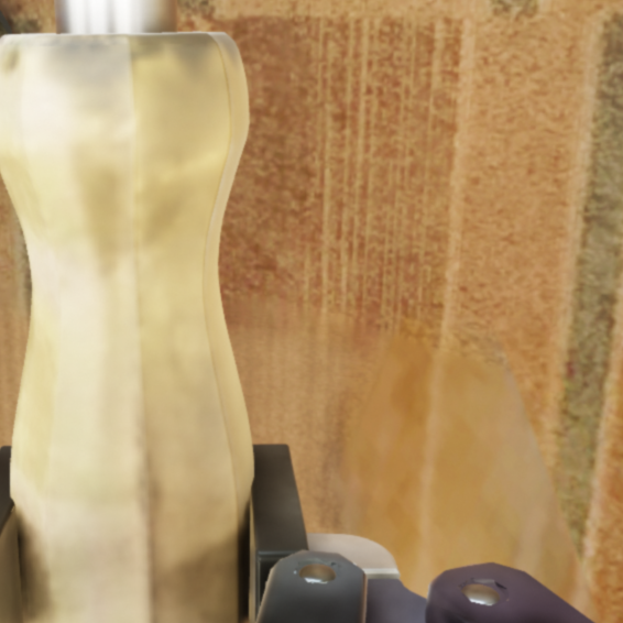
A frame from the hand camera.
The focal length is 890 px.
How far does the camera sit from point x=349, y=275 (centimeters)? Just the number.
95.8
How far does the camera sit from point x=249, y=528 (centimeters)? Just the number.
13.5
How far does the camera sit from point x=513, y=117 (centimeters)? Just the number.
88.9
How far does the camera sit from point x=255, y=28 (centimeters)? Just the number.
89.3
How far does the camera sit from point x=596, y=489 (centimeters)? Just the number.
99.4
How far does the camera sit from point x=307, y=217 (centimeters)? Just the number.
94.5
